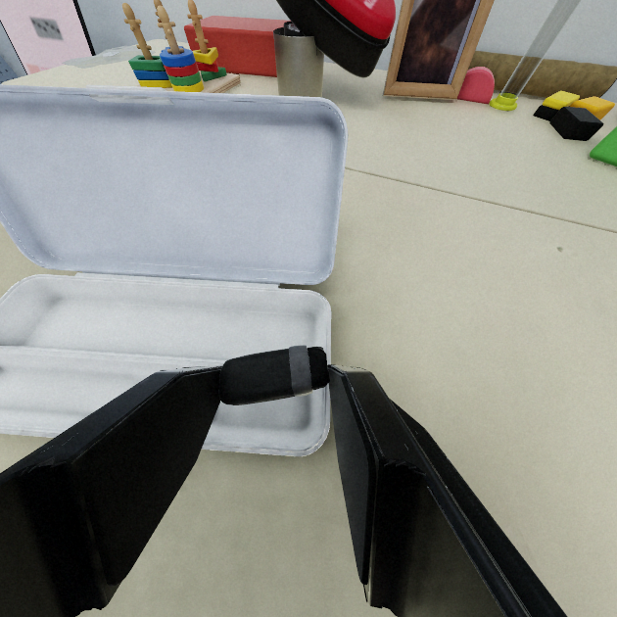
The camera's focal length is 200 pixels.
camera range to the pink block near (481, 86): 12.4 in
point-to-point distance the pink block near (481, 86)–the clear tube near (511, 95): 1.8 in
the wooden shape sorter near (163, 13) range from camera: 10.0 in
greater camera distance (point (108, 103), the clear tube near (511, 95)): the clear tube near (511, 95)
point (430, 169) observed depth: 9.1 in
